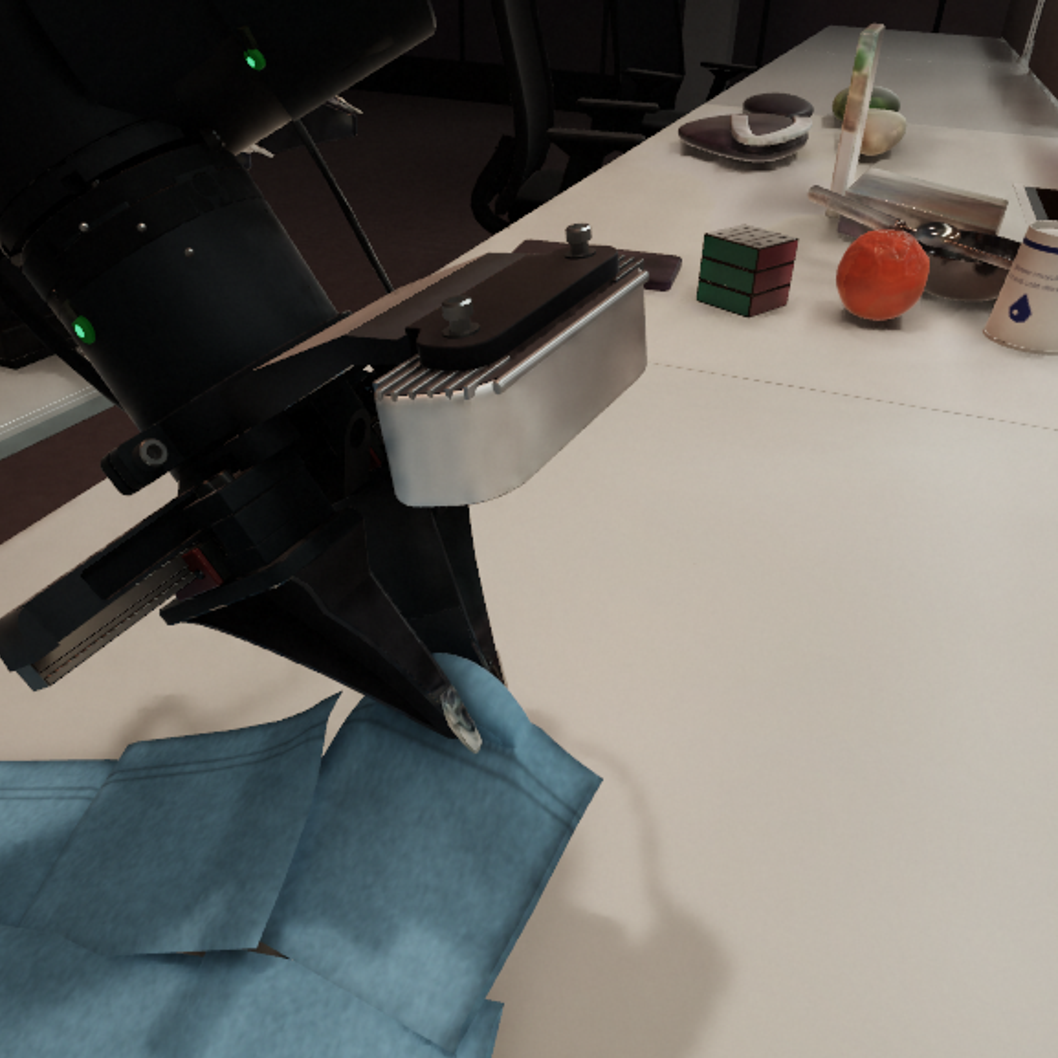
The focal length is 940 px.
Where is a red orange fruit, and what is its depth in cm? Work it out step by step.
Position in the image: (897, 261)
Opposite edges: (836, 275), (927, 275)
Apparent size = 927 - 836 = 91 px
Actual size ~ 7.2 cm
Distance = focal length * actual size / apparent size = 940 * 7.2 / 91 = 74.4 cm
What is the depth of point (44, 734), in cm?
35.5
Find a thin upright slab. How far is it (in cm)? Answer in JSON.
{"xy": [859, 103], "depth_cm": 103.3}
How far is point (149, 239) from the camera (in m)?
0.202
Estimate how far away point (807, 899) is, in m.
0.310
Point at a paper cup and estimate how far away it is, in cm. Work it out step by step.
Position in the image: (1057, 310)
Opposite edges: (1029, 351), (1057, 222)
Apparent size = sqrt((1057 - 1029)**2 + (351 - 222)**2) = 132 px
Actual size ~ 10.8 cm
Distance = focal length * actual size / apparent size = 940 * 10.8 / 132 = 76.9 cm
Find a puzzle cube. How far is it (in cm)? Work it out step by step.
Position in the image: (738, 286)
Opposite edges: (700, 262), (791, 279)
Apparent size = sqrt((791 - 700)**2 + (279 - 262)**2) = 93 px
Actual size ~ 8.0 cm
Distance = focal length * actual size / apparent size = 940 * 8.0 / 93 = 80.9 cm
